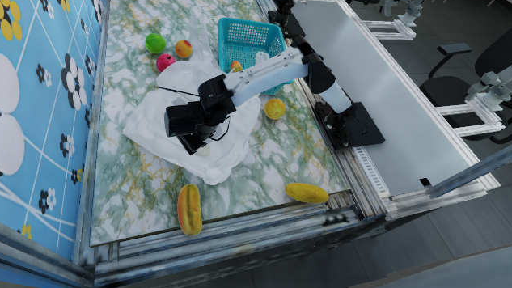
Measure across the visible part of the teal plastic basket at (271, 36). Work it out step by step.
Real size ≈ 26.8 cm
Edges: (217, 45), (285, 45)
Apparent size = 285 - 217 = 68 px
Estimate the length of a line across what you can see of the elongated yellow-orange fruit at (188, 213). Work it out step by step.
Real size ≈ 12.1 cm
Edges: (186, 185), (191, 236)
Apparent size = √((191 - 186)² + (236 - 185)²) = 51 px
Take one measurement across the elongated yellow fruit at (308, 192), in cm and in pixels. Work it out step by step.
Real size ≈ 12.3 cm
Edges: (284, 189), (328, 196)
Apparent size = √((328 - 284)² + (196 - 189)²) = 45 px
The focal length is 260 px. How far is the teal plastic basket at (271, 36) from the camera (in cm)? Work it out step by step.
Distance = focal length × real size / apparent size = 260 × 26.8 / 68 = 102.5 cm
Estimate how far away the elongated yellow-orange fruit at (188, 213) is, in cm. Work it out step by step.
Distance = focal length × real size / apparent size = 260 × 12.1 / 51 = 61.7 cm
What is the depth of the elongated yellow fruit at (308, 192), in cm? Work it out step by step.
Distance = focal length × real size / apparent size = 260 × 12.3 / 45 = 71.1 cm
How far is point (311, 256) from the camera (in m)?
1.384
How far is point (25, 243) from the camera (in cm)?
35.2
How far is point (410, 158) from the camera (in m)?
0.933
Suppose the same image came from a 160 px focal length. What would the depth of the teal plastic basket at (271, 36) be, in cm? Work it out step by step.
Distance = focal length × real size / apparent size = 160 × 26.8 / 68 = 63.1 cm
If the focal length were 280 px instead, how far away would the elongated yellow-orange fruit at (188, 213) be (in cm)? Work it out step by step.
Distance = focal length × real size / apparent size = 280 × 12.1 / 51 = 66.4 cm
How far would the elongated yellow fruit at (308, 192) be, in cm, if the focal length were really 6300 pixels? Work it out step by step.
Distance = focal length × real size / apparent size = 6300 × 12.3 / 45 = 1722.0 cm
